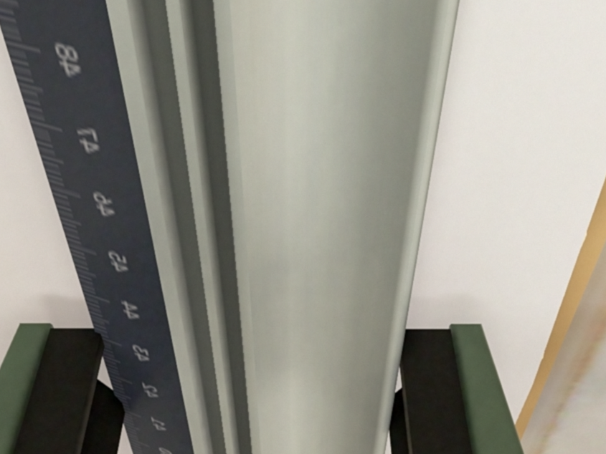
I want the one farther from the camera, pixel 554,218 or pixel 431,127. pixel 554,218
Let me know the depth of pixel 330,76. 75 mm
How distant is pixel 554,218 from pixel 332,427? 49 mm
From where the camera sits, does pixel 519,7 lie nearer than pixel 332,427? yes
